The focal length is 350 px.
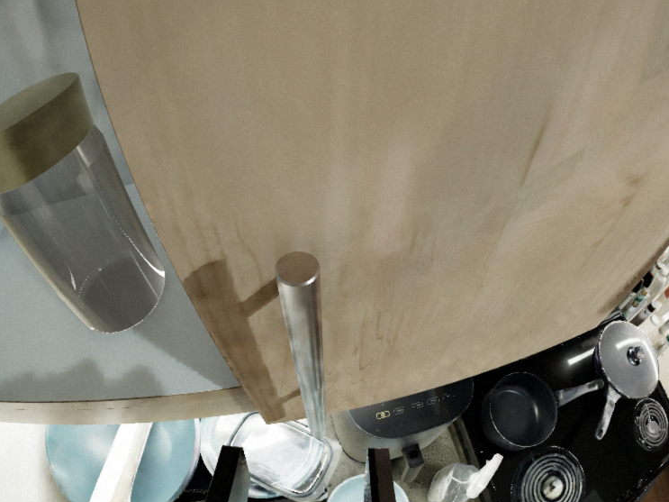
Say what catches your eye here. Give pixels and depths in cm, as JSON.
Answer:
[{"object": "pan lid", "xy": [619, 358], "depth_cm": 76.6}, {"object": "tall clear jar", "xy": [47, 157], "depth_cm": 15.6}, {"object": "clear spray bottle", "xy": [449, 492], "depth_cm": 58.8}, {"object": "black pot", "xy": [515, 401], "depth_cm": 78.9}, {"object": "frying pan", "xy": [604, 420], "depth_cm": 64.8}]

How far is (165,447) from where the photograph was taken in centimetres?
51.8

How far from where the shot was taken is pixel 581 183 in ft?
0.447

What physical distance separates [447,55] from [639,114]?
0.365ft

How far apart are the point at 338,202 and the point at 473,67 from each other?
6.0cm

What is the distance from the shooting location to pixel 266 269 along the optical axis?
0.132 meters

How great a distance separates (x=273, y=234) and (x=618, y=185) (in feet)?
0.580

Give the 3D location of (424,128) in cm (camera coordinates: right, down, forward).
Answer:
(2.7, -3.7, 10.0)

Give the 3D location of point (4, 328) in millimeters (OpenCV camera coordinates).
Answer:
(-368, 86, 265)

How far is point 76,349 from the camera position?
262 mm

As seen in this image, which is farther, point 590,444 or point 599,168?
point 590,444

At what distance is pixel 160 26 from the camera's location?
62 millimetres

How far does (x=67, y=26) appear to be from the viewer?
9.89 inches

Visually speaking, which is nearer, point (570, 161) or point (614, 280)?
point (570, 161)

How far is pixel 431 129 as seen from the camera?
0.101m

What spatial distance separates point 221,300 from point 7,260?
43.5 cm

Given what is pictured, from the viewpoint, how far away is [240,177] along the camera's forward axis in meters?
0.099

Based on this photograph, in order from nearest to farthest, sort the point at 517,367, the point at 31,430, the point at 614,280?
1. the point at 614,280
2. the point at 31,430
3. the point at 517,367
